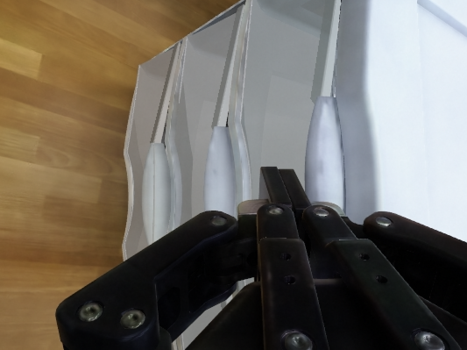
Input: Up or down in the image to point at the spot at pixel (413, 24)?
Output: up
Input: To center the spot at pixel (456, 55) on the gripper's axis, what sideways and vertical motion is required, in mm?
Output: right 129 millimeters, up 45 millimeters
Input: Which way, and how far, should the hand shift sideways to be centered on the spot at pixel (346, 52), in mm?
Output: right 34 millimeters
Input: Tool tip moves 49 millimeters along its heading. Still short of the spot at pixel (456, 55) afterwards? True or false?
Output: true
Input: What up/down adjustment of the end effector, in its own frame, centers it on the spot at pixel (346, 52), in mm?
Output: up 55 millimeters
Input: Where along the depth axis is the spot at pixel (413, 24), counting from the camera, in mm?
Output: 198 millimeters
